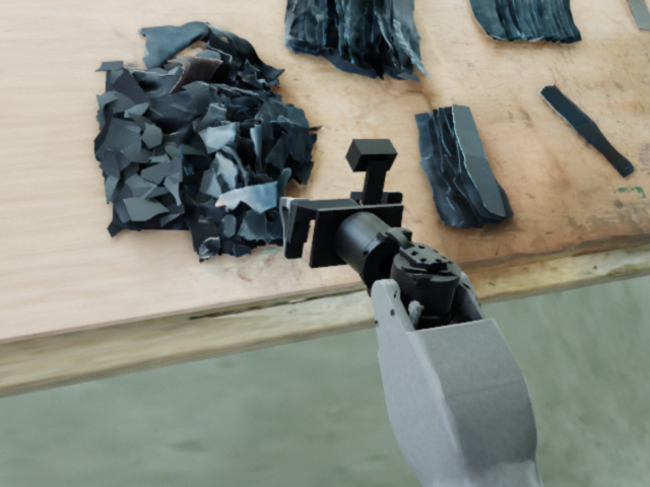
Is the camera more than 40 cm away from the angular scrap at (222, 133)?
A. Yes
B. No
Answer: A.
What depth does the camera see the narrow black strip at (566, 112) at?
A. 116.3 cm
B. 432.9 cm
C. 835.0 cm
D. 224.4 cm
Answer: A.
depth of the point at (192, 322)
A. 86.0 cm
B. 172.0 cm
C. 21.5 cm
D. 43.0 cm
Answer: A.
Which is the far one, the point at (160, 273) or the point at (140, 49)?
A. the point at (140, 49)
B. the point at (160, 273)
Answer: A.
Find the distance between the point at (383, 45) and the camera.
A. 234.5 cm
B. 106.9 cm
Answer: B.
Report the depth value at the point at (599, 106).
A. 120.0 cm
B. 207.3 cm
Answer: A.
Depth estimate for the point at (558, 119), please.
A. 58.7 cm
B. 115.9 cm
Answer: B.
So how far away from us is the point at (265, 273) in this picture?
A. 89.7 cm
B. 46.0 cm
C. 23.5 cm
D. 12.1 cm
Answer: A.
